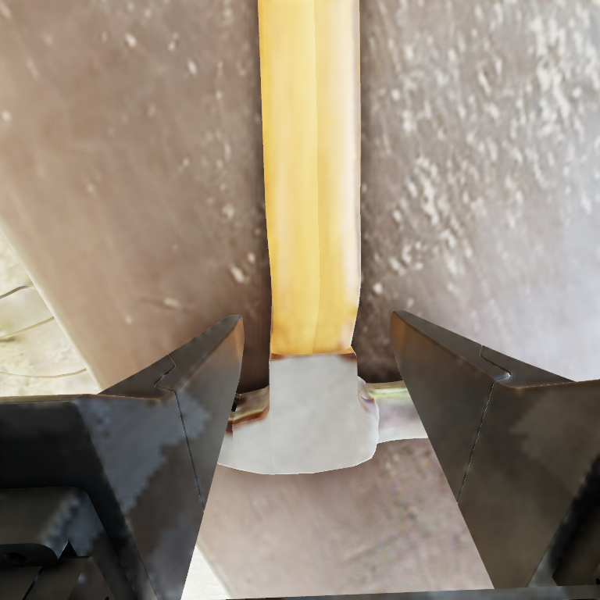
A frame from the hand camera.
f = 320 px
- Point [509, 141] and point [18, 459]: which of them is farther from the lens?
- point [509, 141]
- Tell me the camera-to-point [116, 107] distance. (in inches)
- 4.5 inches
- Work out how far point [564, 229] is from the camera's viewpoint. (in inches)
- 5.1 inches
